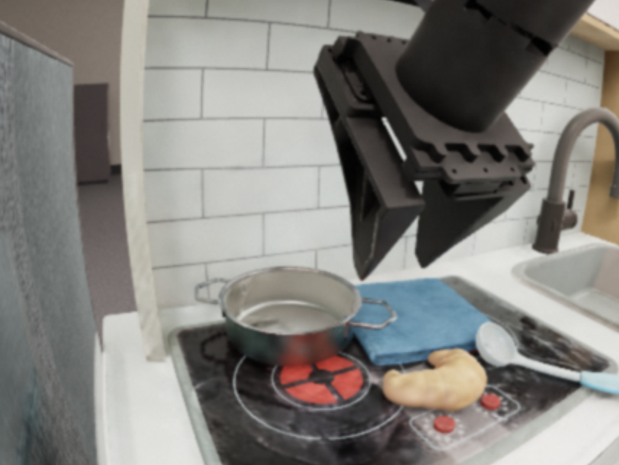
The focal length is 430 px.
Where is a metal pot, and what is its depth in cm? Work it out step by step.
Pixel: (259, 323)
Edge pixels: (222, 316), (397, 316)
Span in pixels = 397 - 222 = 175 px
Actual span ≈ 11.3 cm
Depth = focal length * actual span / span in pixels = 430 * 11.3 / 175 = 27.8 cm
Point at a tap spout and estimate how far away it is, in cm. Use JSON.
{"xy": [556, 178], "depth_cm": 48.6}
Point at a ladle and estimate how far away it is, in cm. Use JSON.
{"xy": [501, 348], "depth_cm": 28.5}
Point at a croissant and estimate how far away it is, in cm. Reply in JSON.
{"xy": [460, 371], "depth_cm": 22.6}
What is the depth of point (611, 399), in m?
0.233
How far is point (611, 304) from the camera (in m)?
0.508
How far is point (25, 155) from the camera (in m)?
0.346
